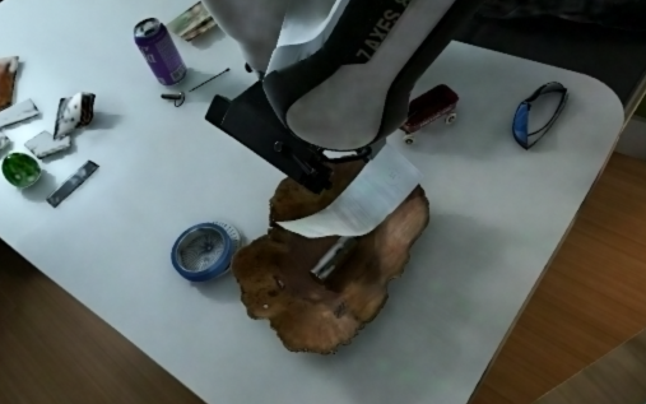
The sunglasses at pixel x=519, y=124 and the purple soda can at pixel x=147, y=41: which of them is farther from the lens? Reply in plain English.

My answer is the purple soda can.

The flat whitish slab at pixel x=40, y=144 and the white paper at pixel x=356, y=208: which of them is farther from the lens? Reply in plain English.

My answer is the flat whitish slab.

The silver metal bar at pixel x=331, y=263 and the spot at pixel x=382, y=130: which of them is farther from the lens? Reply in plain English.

My answer is the silver metal bar at pixel x=331, y=263.

